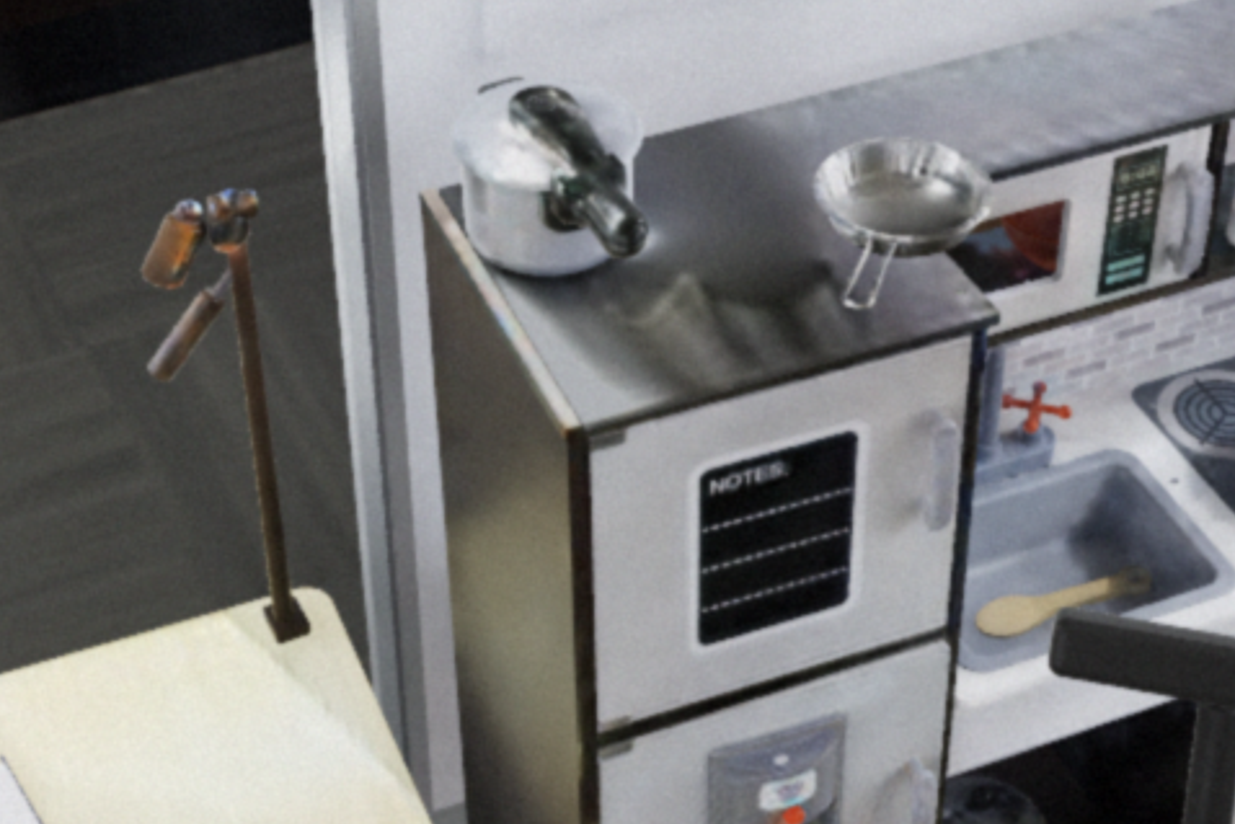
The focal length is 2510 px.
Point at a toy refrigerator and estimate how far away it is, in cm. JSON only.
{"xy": [843, 515], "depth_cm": 175.1}
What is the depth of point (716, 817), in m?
1.874
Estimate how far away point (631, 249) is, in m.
1.635
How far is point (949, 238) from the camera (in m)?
1.747
